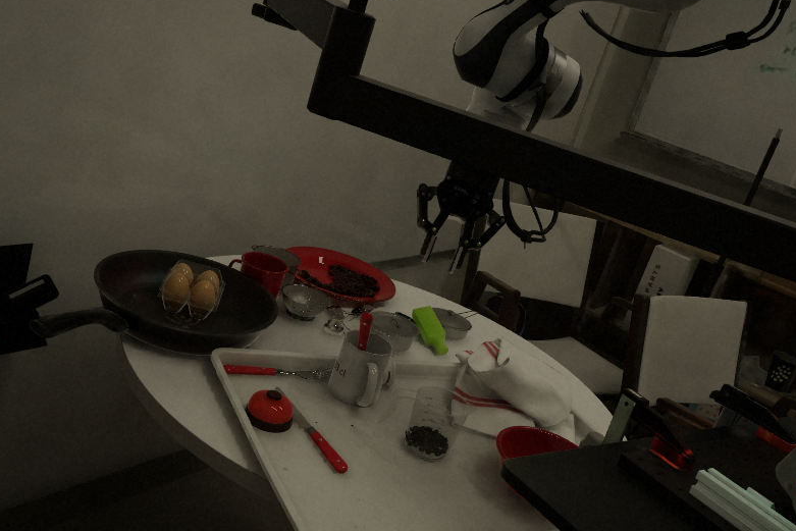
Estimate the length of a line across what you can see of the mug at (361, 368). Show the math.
True size ≈ 7.9 cm
Edge pixels: (335, 360), (384, 376)
Apparent size = sqrt((384 - 335)^2 + (376 - 360)^2) = 52 px
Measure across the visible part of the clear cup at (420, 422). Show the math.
True size ≈ 10.4 cm
Edge pixels: (406, 445), (443, 387)
Apparent size = sqrt((443 - 406)^2 + (445 - 387)^2) = 69 px
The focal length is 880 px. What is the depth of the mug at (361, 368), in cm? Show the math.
Distance = focal length * true size / apparent size = 880 * 7.9 / 52 = 133.7 cm
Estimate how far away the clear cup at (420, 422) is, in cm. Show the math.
Distance = focal length * true size / apparent size = 880 * 10.4 / 69 = 132.6 cm
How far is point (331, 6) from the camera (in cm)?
50.3
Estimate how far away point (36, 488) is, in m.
1.895
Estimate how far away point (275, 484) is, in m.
1.085
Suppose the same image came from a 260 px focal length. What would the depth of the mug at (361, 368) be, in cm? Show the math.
Distance = focal length * true size / apparent size = 260 * 7.9 / 52 = 39.5 cm
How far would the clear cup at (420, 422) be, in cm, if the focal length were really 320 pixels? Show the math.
Distance = focal length * true size / apparent size = 320 * 10.4 / 69 = 48.2 cm
